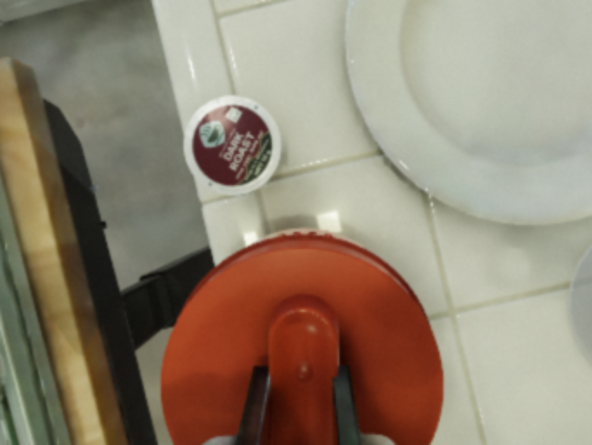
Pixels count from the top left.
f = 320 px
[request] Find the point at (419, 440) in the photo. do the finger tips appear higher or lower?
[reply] higher
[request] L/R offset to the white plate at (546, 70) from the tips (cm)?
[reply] right by 14.6 cm
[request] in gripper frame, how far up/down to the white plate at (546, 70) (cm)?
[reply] up by 12.9 cm
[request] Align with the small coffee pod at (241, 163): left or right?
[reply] left
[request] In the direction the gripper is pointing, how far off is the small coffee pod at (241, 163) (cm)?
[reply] roughly 5.7 cm
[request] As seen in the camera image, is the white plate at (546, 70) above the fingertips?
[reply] yes
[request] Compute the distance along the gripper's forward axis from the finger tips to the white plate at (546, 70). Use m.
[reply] roughly 0.106 m
